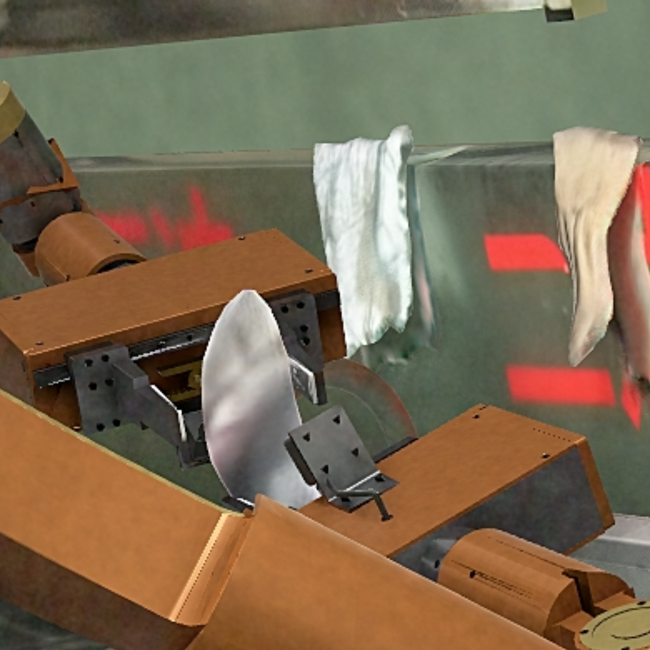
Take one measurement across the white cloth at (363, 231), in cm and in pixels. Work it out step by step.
Actual size ~ 13.6 cm
Endpoints: (363, 138), (363, 345)
Size in the image = 345 - 138 = 207 px
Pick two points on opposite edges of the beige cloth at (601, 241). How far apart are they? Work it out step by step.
Actual size ~ 11.5 cm
Endpoints: (597, 128), (605, 331)
Size in the image = sqrt((605 - 597)**2 + (331 - 128)**2) = 203 px
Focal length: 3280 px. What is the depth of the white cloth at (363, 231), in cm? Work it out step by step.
Distance = focal length * actual size / size in the image = 3280 * 13.6 / 207 = 215.5 cm
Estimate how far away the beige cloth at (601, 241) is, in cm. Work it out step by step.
Distance = focal length * actual size / size in the image = 3280 * 11.5 / 203 = 185.8 cm
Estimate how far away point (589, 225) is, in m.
1.855
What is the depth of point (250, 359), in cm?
145.0
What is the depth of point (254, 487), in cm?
147.7
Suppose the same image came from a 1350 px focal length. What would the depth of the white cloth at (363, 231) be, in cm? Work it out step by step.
Distance = focal length * actual size / size in the image = 1350 * 13.6 / 207 = 88.7 cm
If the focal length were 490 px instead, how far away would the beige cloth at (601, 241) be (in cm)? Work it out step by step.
Distance = focal length * actual size / size in the image = 490 * 11.5 / 203 = 27.8 cm
